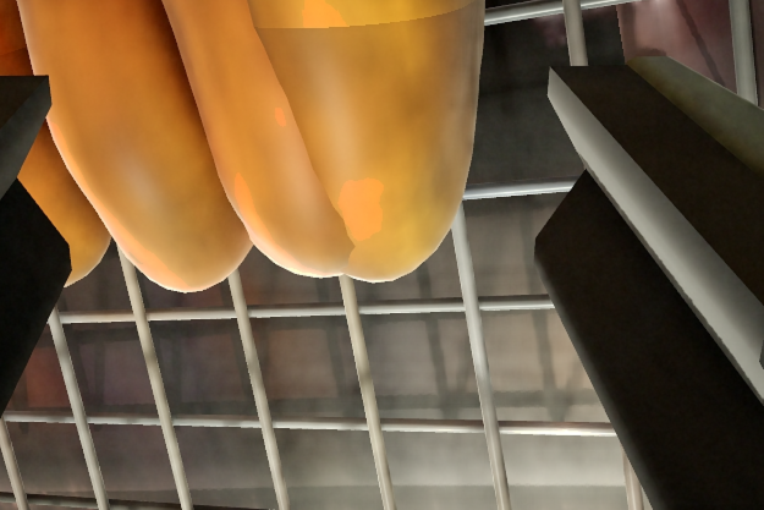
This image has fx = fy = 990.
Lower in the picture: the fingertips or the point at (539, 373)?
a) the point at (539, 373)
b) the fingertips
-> a) the point at (539, 373)
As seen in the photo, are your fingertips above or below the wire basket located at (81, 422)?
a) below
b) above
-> b) above
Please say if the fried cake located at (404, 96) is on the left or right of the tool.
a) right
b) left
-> a) right
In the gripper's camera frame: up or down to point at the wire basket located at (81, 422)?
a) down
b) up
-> a) down
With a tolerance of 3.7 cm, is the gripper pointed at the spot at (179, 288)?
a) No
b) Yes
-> a) No
